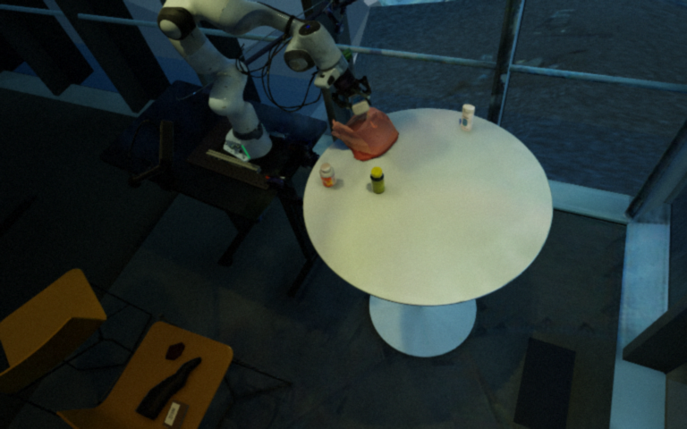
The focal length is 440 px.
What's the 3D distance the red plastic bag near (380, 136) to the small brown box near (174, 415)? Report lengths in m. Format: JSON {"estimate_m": 1.30}
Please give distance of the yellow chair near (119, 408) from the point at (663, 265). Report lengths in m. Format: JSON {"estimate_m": 2.75}
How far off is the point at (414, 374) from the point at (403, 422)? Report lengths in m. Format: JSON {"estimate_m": 0.24}
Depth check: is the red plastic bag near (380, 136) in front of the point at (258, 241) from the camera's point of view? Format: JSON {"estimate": true}
